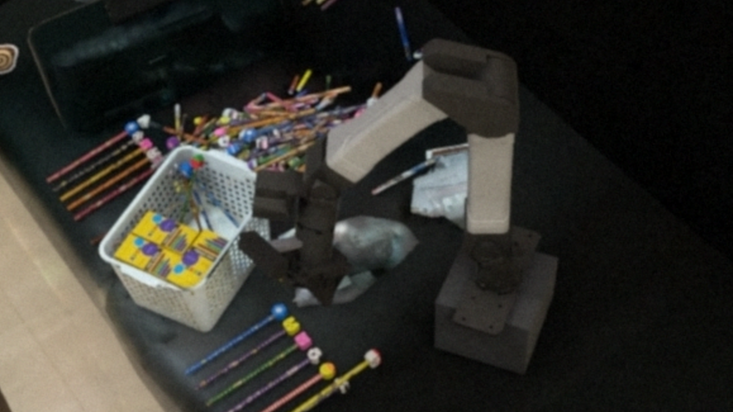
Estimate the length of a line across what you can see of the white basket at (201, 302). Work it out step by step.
True span ~ 29.5 cm
Opposite edges: (141, 306), (242, 161)
Apparent span = sqrt((242 - 141)**2 + (306 - 161)**2) = 177 px
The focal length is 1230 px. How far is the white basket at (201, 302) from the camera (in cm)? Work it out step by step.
Distance = focal length * true span / apparent span = 1230 * 29.5 / 177 = 205.0 cm
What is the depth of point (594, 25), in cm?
190.0
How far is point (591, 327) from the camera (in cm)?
185.6
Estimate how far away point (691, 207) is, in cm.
184.8
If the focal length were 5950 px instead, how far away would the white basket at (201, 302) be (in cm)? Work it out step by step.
Distance = focal length * true span / apparent span = 5950 * 29.5 / 177 = 991.7 cm
